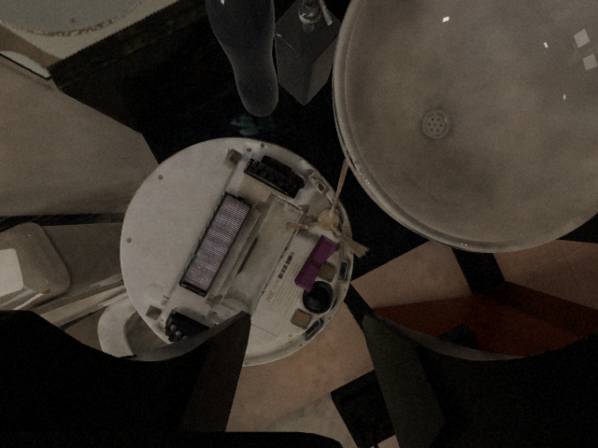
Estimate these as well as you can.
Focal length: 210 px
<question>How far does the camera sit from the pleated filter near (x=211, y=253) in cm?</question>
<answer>29.9cm</answer>
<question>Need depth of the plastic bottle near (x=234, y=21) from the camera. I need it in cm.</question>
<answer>18.7cm</answer>
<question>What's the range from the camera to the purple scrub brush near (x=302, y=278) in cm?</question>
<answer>28.2cm</answer>
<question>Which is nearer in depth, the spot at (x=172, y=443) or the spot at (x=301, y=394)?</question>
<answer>the spot at (x=172, y=443)</answer>
